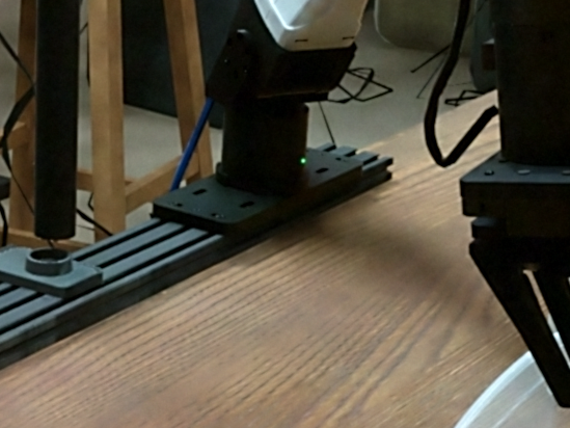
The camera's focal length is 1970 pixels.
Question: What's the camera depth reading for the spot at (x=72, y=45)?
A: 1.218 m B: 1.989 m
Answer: A

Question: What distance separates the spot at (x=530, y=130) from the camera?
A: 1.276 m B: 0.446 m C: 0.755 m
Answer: C

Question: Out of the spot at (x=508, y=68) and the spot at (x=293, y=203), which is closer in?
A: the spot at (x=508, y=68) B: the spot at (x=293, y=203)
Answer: A

